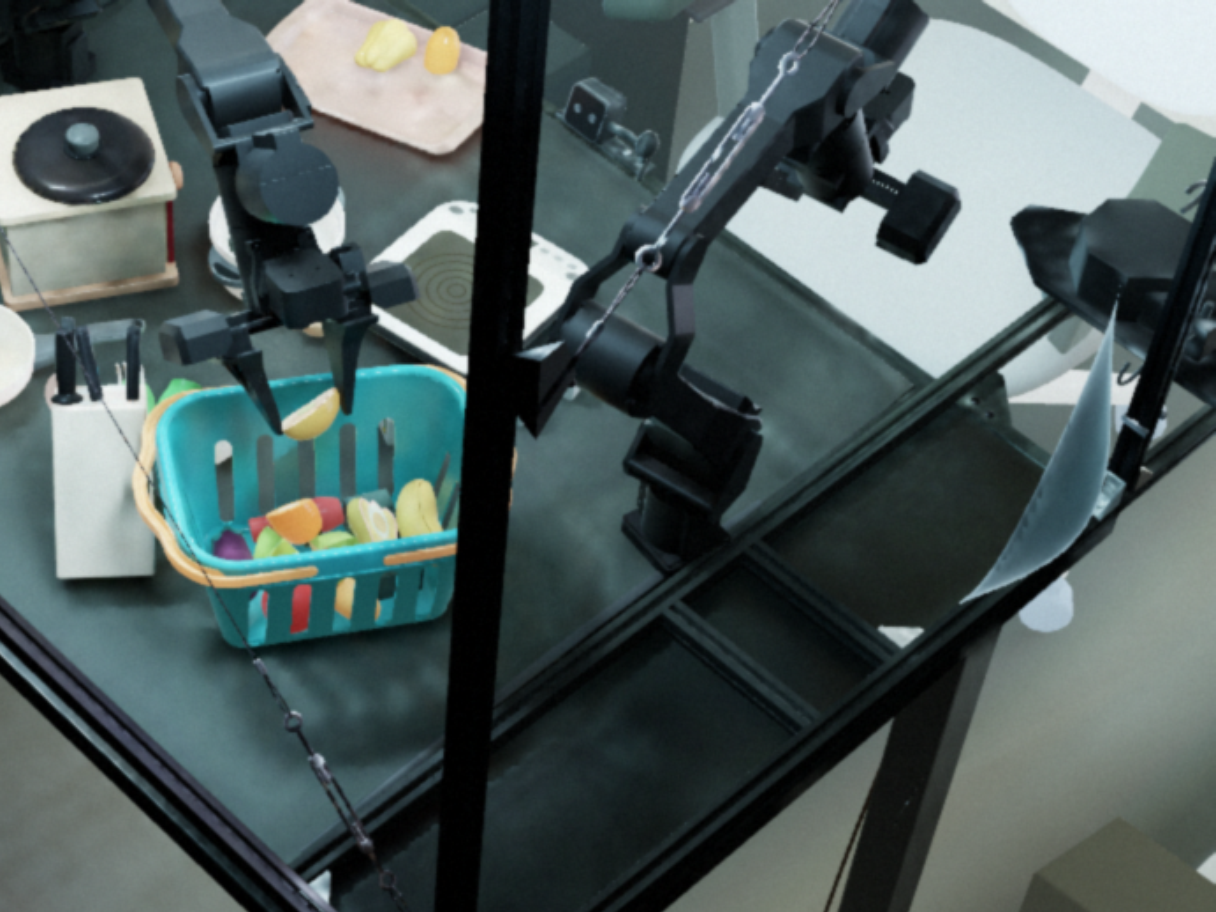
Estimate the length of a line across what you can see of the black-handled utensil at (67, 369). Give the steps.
True size ≈ 5.6 cm
Endpoints: (67, 329), (67, 404)
Size in pixels = 404 - 329 = 75 px
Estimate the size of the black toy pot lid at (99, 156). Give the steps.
True size ≈ 11.6 cm
Endpoints: (12, 156), (154, 156)
Size in pixels = 154 - 12 = 142 px
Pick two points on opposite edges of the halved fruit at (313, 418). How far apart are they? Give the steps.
True size ≈ 4.9 cm
Endpoints: (287, 436), (339, 401)
Size in pixels = sqrt((339 - 287)^2 + (436 - 401)^2) = 63 px
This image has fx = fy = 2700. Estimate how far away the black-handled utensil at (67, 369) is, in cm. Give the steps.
Distance = focal length * true size / size in pixels = 2700 * 5.6 / 75 = 201.6 cm
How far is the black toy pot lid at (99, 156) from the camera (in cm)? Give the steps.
Distance = focal length * true size / size in pixels = 2700 * 11.6 / 142 = 220.6 cm
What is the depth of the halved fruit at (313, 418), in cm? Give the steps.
Distance = focal length * true size / size in pixels = 2700 * 4.9 / 63 = 210.0 cm
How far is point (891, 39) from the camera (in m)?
1.928
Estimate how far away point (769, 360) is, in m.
2.293
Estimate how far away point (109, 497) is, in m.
2.039
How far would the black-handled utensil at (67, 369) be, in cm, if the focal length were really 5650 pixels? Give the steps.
Distance = focal length * true size / size in pixels = 5650 * 5.6 / 75 = 421.9 cm
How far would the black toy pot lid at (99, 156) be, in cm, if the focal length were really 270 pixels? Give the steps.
Distance = focal length * true size / size in pixels = 270 * 11.6 / 142 = 22.1 cm
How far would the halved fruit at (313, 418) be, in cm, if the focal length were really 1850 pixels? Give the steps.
Distance = focal length * true size / size in pixels = 1850 * 4.9 / 63 = 143.9 cm
